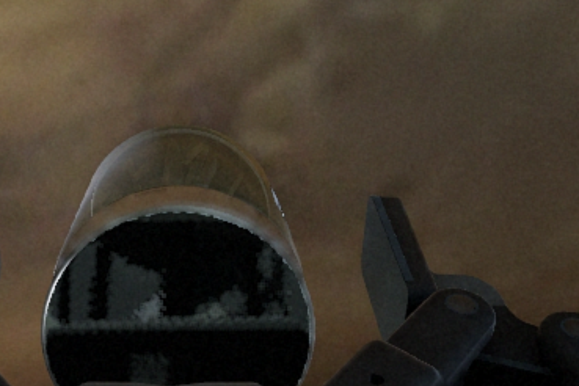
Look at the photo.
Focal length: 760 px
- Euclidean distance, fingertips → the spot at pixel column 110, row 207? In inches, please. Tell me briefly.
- My estimate: 0.8 inches.
